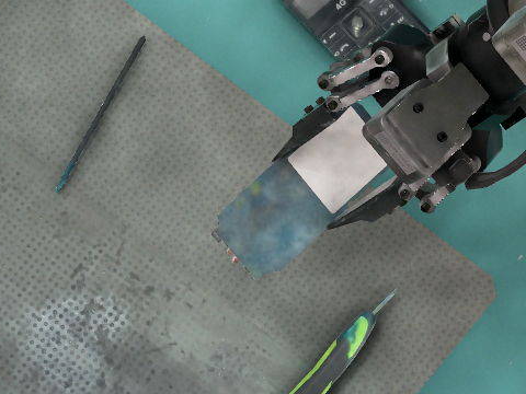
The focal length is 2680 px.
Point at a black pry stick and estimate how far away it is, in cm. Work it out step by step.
Position in the image: (65, 174)
Edges: (56, 192), (144, 36)
Size in pixels = √((144 − 56)² + (192 − 36)²) = 179 px
True size ≈ 11.2 cm
Depth = focal length × true size / size in pixels = 2680 × 11.2 / 179 = 167.7 cm
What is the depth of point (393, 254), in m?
1.625
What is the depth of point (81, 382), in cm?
160.8
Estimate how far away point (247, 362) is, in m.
1.611
